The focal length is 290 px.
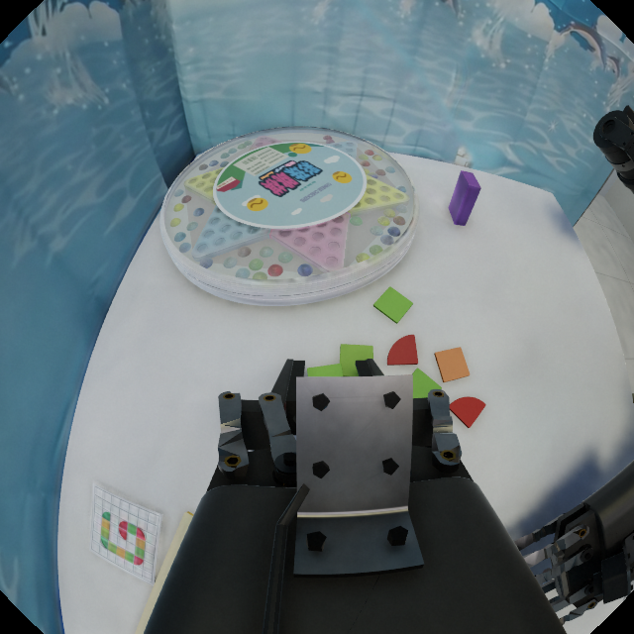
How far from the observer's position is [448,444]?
0.09 metres

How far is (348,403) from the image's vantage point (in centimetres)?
6.3

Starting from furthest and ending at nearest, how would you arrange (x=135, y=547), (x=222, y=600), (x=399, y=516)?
1. (x=135, y=547)
2. (x=399, y=516)
3. (x=222, y=600)

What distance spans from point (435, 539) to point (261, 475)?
0.192ft

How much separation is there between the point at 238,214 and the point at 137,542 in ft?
1.00

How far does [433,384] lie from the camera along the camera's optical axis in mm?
209

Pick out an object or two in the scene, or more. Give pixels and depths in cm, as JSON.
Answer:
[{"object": "purple block", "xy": [467, 194], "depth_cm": 25.9}]

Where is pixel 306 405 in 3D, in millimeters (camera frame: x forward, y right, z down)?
(63, -2, 20)

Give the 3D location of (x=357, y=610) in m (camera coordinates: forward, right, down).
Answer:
(0.034, 0.008, 0.056)

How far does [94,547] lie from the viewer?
0.14 meters

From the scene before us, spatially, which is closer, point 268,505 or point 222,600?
point 222,600

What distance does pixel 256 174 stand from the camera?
11.44 inches

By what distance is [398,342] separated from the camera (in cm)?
22.6

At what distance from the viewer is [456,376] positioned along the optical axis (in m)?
0.21

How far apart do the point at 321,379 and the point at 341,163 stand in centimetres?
30.5

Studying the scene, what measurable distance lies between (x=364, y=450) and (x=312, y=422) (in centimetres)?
1.4

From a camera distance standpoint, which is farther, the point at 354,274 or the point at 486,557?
the point at 354,274

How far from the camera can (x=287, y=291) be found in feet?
0.74
